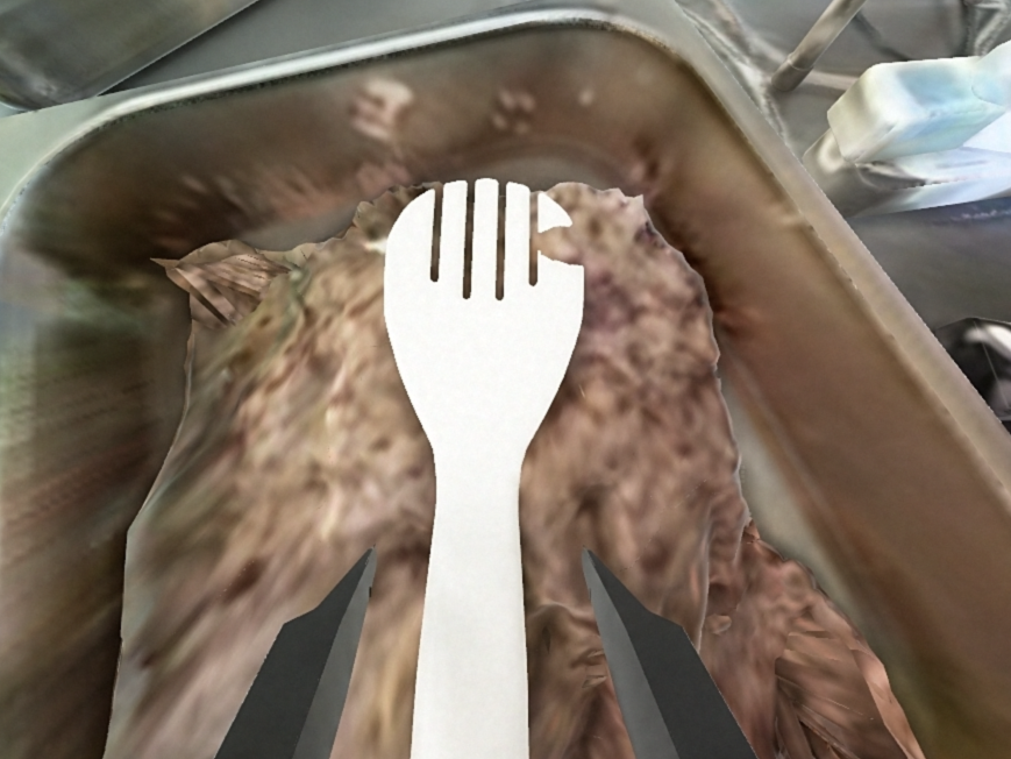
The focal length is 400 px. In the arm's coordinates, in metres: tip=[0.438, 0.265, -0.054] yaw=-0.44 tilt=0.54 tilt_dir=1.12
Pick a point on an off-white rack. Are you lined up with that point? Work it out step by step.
Off-white rack: pixel (835, 15)
Where the gripper would land: (476, 541)
Error right in the picture ≈ 0.213 m
Error up in the picture ≈ 0.277 m
Picture right, in the arm's axes = (cos(yaw), sin(yaw)) = (cos(-0.44), sin(-0.44)) = (0.905, -0.426)
Picture up, in the arm's axes = (-sin(yaw), cos(yaw)) = (0.426, 0.905)
Move = error right × picture right + error up × picture up = 0.213 × (0.905, -0.426) + 0.277 × (0.426, 0.905) = (0.311, 0.160) m
Target = tip + move = (0.438, 0.265) + (0.311, 0.160) = (0.749, 0.425) m
Length of the move = √(0.311² + 0.160²) = 0.350 m
Lined up (within 0.02 m)? 0.350 ≥ 0.02, so no
